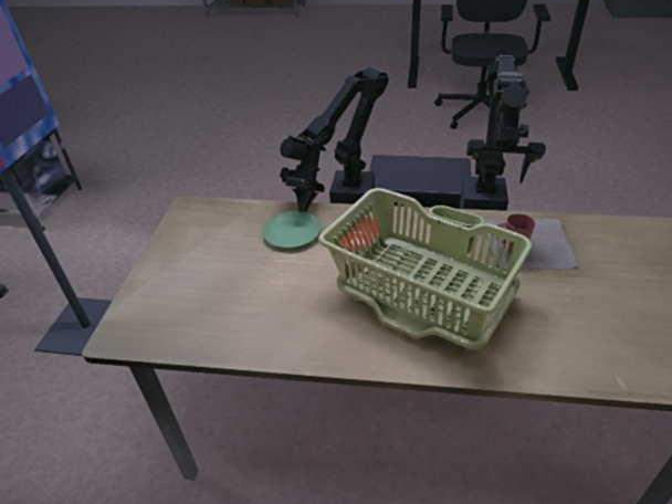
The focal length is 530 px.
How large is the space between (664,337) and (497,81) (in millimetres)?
747

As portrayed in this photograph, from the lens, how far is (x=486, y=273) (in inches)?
54.53

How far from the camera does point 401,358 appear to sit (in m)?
1.253

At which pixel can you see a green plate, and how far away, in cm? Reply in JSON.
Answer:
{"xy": [275, 230], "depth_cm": 164.4}

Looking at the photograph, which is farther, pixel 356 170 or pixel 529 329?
pixel 356 170

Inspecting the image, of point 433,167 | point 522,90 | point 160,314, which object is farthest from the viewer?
point 433,167

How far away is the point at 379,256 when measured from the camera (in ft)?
4.760

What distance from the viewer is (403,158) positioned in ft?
7.112

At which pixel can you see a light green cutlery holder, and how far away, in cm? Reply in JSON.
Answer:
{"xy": [442, 213], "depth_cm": 146.1}

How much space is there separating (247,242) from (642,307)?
3.589 feet

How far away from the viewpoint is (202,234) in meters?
1.649

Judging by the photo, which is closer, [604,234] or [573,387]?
[573,387]

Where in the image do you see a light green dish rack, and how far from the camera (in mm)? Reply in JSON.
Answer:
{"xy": [403, 263], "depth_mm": 1432}

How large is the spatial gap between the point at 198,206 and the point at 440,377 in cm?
99.7

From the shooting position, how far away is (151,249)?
160.7 cm

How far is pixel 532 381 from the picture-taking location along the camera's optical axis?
1.186 metres

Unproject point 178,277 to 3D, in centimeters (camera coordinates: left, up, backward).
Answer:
(44.8, -7.4, -150.5)

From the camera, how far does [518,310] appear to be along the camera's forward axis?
4.433 ft

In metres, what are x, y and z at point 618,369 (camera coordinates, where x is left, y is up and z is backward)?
(-0.640, -0.267, -1.199)

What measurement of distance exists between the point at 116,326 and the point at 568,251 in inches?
49.27
